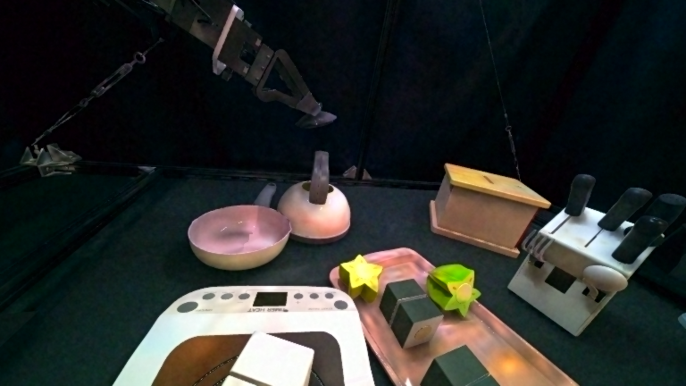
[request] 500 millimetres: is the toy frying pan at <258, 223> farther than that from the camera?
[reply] no
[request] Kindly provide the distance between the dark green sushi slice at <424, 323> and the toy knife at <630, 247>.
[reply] ~194 millimetres
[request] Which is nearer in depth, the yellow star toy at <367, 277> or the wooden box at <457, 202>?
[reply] the yellow star toy
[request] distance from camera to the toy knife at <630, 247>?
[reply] ~189 millimetres
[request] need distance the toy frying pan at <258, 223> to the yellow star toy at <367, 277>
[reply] ~190 millimetres
